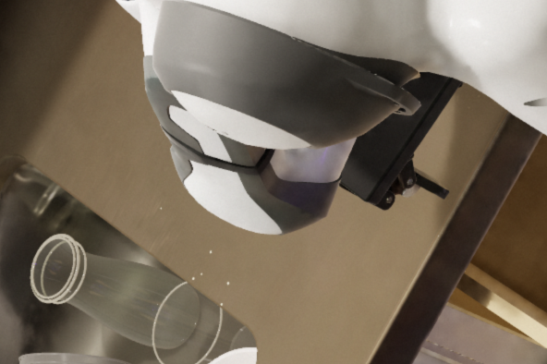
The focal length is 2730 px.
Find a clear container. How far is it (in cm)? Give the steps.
Pixel: (117, 302)
Opposite edges: (89, 315), (113, 258)
Apparent span = √((113 − 89)² + (315 − 258)²) = 62 px
True span ≈ 5.3 cm
Distance from the camera = focal length × true span / apparent span = 2730 × 5.3 / 62 = 233.4 cm
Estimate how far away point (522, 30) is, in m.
1.179
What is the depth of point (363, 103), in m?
1.205
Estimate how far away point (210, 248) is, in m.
2.093
